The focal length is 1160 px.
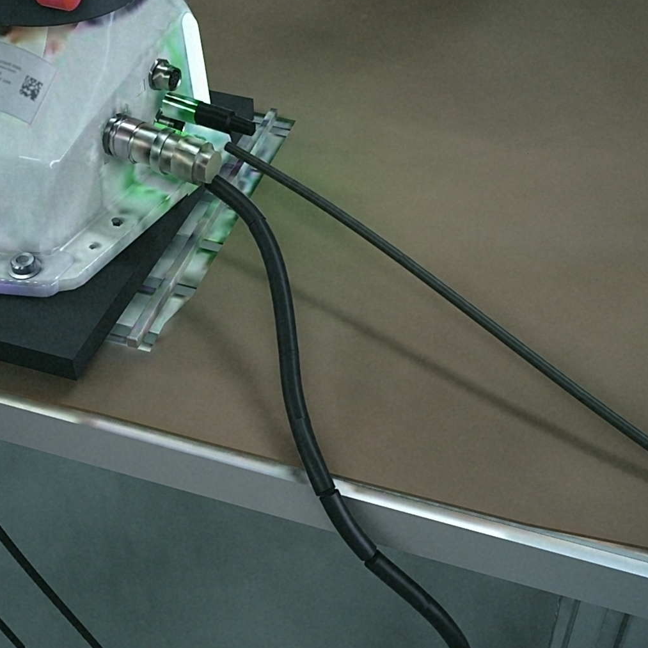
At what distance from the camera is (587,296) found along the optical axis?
0.63m

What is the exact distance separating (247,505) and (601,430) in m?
0.17

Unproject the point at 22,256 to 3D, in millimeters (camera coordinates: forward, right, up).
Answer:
(591, -154, 34)

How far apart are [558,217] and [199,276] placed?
21.2 cm

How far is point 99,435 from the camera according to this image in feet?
1.85

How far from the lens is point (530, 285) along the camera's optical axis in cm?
63.3

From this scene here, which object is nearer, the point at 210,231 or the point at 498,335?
the point at 498,335

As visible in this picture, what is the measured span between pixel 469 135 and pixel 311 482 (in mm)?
301

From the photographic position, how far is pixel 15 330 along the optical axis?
572 mm

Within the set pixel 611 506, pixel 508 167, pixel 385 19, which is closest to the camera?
pixel 611 506

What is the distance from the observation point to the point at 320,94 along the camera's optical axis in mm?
768

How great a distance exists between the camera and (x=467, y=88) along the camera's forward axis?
77.5 cm

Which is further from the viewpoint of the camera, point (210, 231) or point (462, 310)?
point (210, 231)

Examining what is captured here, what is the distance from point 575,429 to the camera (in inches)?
22.00

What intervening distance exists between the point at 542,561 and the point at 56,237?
0.29 meters

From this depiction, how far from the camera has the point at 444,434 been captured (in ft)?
1.82

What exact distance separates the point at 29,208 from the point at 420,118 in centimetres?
27.7

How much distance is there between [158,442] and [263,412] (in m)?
0.05

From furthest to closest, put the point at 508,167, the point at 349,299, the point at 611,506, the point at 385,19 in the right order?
1. the point at 385,19
2. the point at 508,167
3. the point at 349,299
4. the point at 611,506

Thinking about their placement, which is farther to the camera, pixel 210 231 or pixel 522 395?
pixel 210 231

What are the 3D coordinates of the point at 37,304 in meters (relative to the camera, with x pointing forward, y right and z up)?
(0.586, -0.144, 0.010)

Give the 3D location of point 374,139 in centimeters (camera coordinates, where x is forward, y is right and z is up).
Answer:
(73.1, 3.2, 11.6)

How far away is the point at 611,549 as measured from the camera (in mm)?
512
